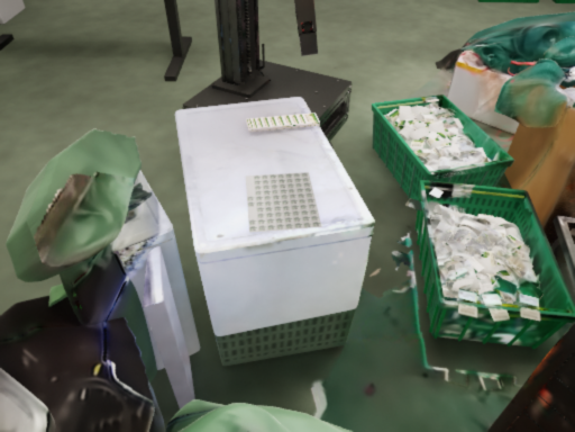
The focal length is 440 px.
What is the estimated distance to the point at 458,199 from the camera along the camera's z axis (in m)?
1.696

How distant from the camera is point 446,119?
79.87 inches

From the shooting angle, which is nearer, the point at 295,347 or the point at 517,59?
the point at 295,347

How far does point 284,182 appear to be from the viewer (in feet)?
3.389

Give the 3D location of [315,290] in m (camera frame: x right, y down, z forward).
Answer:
(0.066, 0.178, 1.045)

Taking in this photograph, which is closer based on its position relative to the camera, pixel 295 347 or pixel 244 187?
pixel 244 187

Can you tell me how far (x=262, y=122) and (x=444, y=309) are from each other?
0.760 meters

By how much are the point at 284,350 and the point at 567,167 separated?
45.79 inches

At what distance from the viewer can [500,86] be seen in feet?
7.328

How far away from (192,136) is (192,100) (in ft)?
2.040

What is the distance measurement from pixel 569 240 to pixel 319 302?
1025 mm

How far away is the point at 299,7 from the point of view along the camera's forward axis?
932mm

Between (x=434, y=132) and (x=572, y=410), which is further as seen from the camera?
(x=434, y=132)

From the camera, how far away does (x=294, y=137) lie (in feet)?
3.881

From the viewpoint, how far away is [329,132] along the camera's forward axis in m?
1.834

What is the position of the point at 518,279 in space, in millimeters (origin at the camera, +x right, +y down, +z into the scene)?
(726, 199, 1375)

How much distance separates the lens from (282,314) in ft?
3.544
